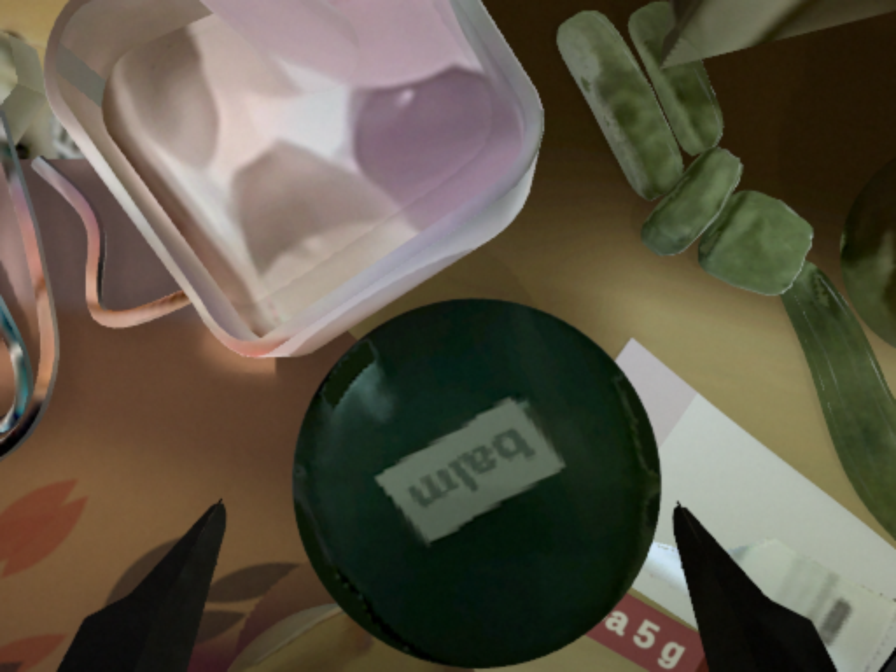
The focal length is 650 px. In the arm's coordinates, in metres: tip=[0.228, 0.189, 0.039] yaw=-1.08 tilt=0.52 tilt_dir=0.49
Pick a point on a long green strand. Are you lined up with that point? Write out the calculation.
Long green strand: pixel (861, 434)
Going straight down, the gripper lands at: (447, 460)
Offset right in the image ~ 0.123 m
Offset up in the image ~ 0.002 m
Image right, in the arm's axes = (cos(yaw), sin(yaw)) = (cos(-1.08), sin(-1.08)) = (0.471, -0.882)
Image up, in the arm's axes = (-sin(yaw), cos(yaw)) = (0.882, 0.471)
Move = offset right * image right + offset up * image up = 0.123 * (0.471, -0.882) + 0.002 * (0.882, 0.471) = (0.060, -0.108) m
Target = tip + move = (0.228, 0.189) + (0.060, -0.108) = (0.288, 0.081) m
Distance to move = sqrt(0.060**2 + (-0.108)**2) = 0.124 m
Lined up (within 0.02 m)? 0.124 >= 0.02, so no
